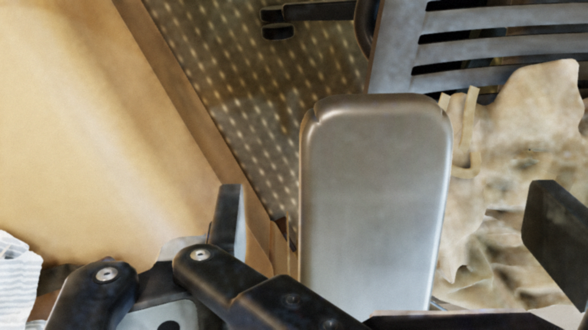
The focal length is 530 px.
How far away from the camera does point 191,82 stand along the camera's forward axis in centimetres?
84.9

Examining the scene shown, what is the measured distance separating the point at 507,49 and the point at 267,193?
558 millimetres

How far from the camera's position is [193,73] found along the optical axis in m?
0.843

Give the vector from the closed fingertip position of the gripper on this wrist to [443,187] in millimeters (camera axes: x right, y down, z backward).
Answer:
(24, -1, -9)

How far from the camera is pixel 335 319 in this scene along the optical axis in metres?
0.086

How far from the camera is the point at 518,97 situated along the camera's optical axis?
1.413ft

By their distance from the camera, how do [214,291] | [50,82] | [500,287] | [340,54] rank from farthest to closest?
[340,54] → [500,287] → [50,82] → [214,291]

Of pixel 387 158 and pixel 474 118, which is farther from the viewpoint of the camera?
pixel 474 118

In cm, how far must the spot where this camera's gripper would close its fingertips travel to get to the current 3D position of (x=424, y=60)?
28.0

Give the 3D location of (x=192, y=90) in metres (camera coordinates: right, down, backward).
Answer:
(-0.150, -0.110, -0.775)

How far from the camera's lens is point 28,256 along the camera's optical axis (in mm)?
463

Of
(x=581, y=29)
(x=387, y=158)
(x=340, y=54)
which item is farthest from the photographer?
(x=340, y=54)

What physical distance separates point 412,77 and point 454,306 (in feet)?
1.315

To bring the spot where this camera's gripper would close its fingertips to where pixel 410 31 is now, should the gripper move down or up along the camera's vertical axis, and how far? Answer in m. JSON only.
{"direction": "up", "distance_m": 0.112}

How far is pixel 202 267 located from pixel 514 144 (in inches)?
16.49

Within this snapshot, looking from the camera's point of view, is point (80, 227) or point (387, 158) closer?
point (387, 158)

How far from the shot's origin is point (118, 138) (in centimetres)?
47.3

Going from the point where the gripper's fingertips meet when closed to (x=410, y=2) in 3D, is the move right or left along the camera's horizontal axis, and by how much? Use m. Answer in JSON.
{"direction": "right", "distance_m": 0.060}

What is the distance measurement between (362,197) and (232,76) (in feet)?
2.283

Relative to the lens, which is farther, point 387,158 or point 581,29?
point 581,29

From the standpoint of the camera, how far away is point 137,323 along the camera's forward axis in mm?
107

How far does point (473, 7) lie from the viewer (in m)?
0.419

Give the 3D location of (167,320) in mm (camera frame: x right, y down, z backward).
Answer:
(-26, 32, -110)

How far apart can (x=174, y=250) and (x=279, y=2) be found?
730 mm

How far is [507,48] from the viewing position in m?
0.444

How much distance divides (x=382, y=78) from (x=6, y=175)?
330 mm

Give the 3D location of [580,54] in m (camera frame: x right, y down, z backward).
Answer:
(0.265, -0.103, -0.488)
